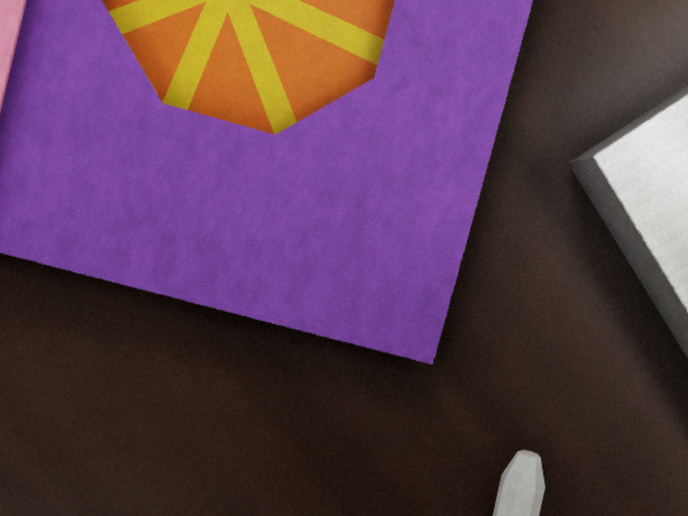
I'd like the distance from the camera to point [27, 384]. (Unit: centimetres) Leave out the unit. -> 23
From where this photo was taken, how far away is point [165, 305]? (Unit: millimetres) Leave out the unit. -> 234
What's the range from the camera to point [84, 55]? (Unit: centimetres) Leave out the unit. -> 21
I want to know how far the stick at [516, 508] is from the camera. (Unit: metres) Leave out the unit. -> 0.21
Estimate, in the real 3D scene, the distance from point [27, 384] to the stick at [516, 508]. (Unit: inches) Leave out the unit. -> 5
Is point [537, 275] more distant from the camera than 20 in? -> No
